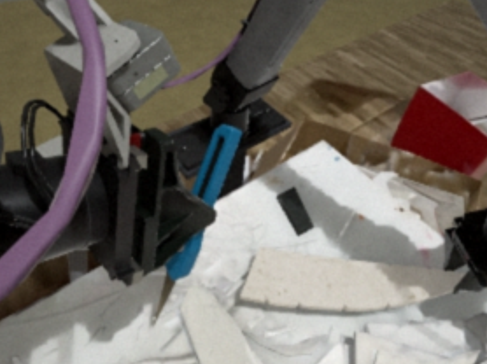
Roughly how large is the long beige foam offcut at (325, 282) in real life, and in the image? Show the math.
True size ≈ 22.6 cm
Endpoints: (248, 273), (436, 297)
Size in pixels = √((436 - 248)² + (297 - 273)²) = 190 px
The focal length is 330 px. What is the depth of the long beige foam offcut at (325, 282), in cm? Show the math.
Depth = focal length · true size / size in pixels = 330 · 22.6 / 190 = 39.3 cm
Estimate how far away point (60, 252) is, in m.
0.179
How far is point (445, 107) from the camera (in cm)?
105.4
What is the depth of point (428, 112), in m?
1.116
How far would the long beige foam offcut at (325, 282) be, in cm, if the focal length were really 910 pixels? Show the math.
Depth = focal length · true size / size in pixels = 910 · 22.6 / 190 = 108.2 cm
